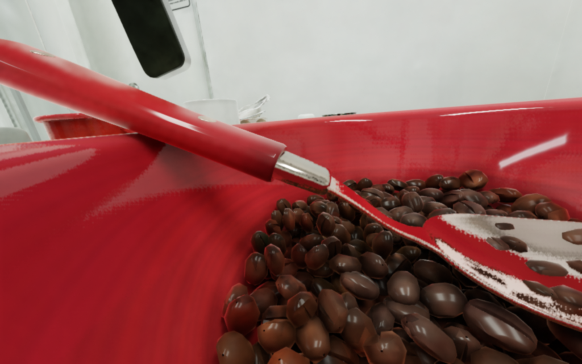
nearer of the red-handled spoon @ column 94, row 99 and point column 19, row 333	point column 19, row 333
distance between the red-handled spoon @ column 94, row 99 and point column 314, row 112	82.1 cm
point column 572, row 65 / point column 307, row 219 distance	103.6 cm
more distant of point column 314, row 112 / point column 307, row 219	point column 314, row 112
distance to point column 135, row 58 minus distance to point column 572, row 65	34.9 cm
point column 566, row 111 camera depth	7.5 cm
